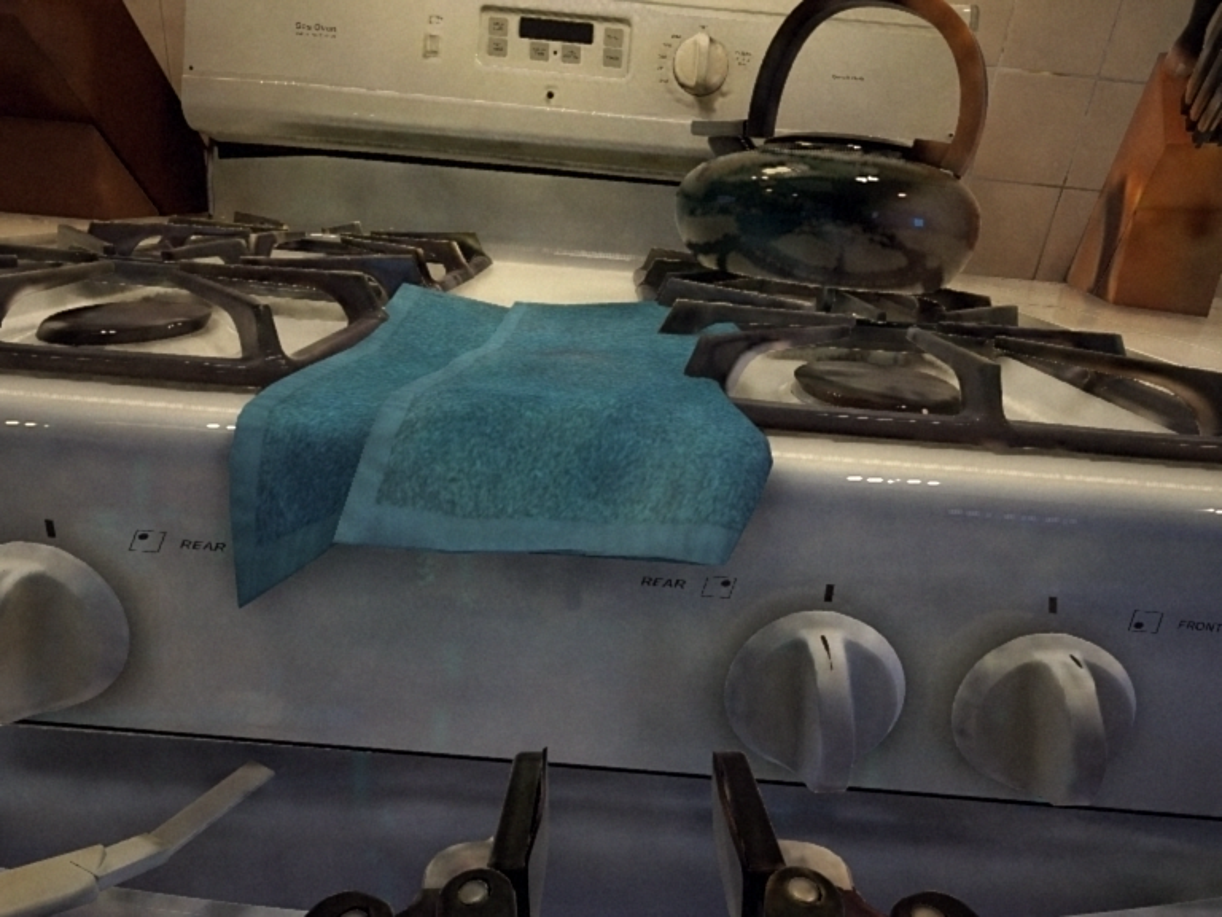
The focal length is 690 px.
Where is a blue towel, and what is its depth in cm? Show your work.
Position in the image: (357, 462)
Opposite edges: (230, 454), (736, 408)
Span in pixels = √((736 − 230)² + (454 − 408)²) = 508 px
Actual span ≈ 16.3 cm
Depth = focal length × actual span ÷ span in pixels = 690 × 16.3 ÷ 508 = 22.1 cm
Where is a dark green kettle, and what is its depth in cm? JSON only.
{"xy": [914, 207], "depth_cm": 43.2}
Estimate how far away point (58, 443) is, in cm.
22.2
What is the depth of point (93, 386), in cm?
25.8
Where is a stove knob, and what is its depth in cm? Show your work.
Position in the image: (828, 677)
Opposite edges: (744, 644), (884, 737)
Span in pixels = √((884 − 744)² + (737 − 644)²) = 168 px
Actual span ≈ 5.4 cm
Depth = focal length × actual span ÷ span in pixels = 690 × 5.4 ÷ 168 = 22.2 cm
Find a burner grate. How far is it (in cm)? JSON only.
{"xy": [75, 266], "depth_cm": 31.9}
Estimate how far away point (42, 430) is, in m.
0.222
